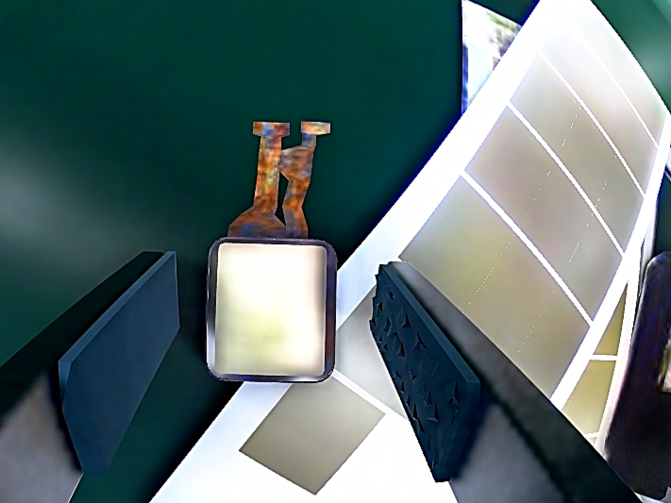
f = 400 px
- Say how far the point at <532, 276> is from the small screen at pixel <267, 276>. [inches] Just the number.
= 3.5
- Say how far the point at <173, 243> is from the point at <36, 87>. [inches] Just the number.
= 2.7
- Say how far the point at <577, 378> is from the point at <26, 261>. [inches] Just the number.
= 7.6
